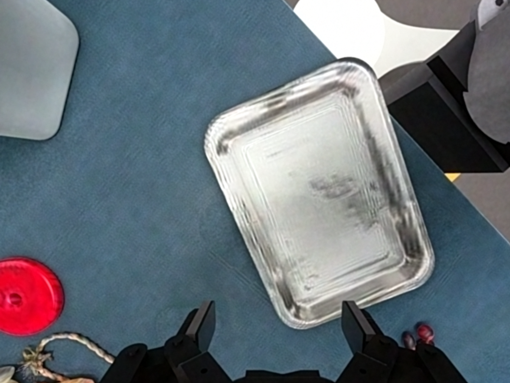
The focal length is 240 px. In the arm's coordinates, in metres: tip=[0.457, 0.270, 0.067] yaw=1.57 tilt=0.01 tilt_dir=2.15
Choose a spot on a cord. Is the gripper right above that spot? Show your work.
Cord: at (34, 356)
Spot straight below the gripper: (274, 252)
Error right in the image ≈ -0.299 m
Error up in the image ≈ -0.132 m
Image right, in the arm's axes = (cos(yaw), sin(yaw)) = (cos(1.57), sin(1.57)) = (0.001, 1.000)
Image up, in the arm's axes = (-sin(yaw), cos(yaw)) = (-1.000, 0.001)
Move = error right × image right + error up × image up = -0.299 × (0.001, 1.000) + (-0.132) × (-1.000, 0.001) = (0.132, -0.299) m
Target = tip + move = (0.457, 0.270) + (0.132, -0.299) = (0.589, -0.029) m
Distance to move = √(0.132² + (-0.299)²) = 0.327 m
Lined up (within 0.02 m)? 0.327 ≥ 0.02, so no
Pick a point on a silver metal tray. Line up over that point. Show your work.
Silver metal tray: at (302, 181)
Spot straight below the gripper: (274, 252)
Error right in the image ≈ 0.031 m
Error up in the image ≈ 0.085 m
Image right, in the arm's axes = (cos(yaw), sin(yaw)) = (cos(1.57), sin(1.57)) = (0.001, 1.000)
Image up, in the arm's axes = (-sin(yaw), cos(yaw)) = (-1.000, 0.001)
Move = error right × image right + error up × image up = 0.031 × (0.001, 1.000) + 0.085 × (-1.000, 0.001) = (-0.085, 0.031) m
Target = tip + move = (0.457, 0.270) + (-0.085, 0.031) = (0.372, 0.301) m
Distance to move = √((-0.085)² + 0.031²) = 0.090 m
Already lined up (within 0.02 m)? 0.090 ≥ 0.02, so no
